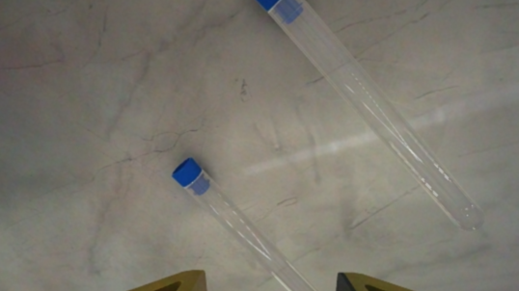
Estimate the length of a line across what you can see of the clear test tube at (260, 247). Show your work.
True span ~ 1.5 cm
Opposite edges: (252, 256), (270, 239)
Span in the image = sqrt((270 - 252)**2 + (256 - 239)**2) = 25 px
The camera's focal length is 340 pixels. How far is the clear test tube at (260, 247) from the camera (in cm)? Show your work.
Depth = focal length * true span / span in the image = 340 * 1.5 / 25 = 20.4 cm
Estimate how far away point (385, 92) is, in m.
0.166
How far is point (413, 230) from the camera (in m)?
0.199
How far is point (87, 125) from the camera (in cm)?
20.9
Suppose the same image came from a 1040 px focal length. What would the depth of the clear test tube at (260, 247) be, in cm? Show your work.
Depth = focal length * true span / span in the image = 1040 * 1.5 / 25 = 62.4 cm
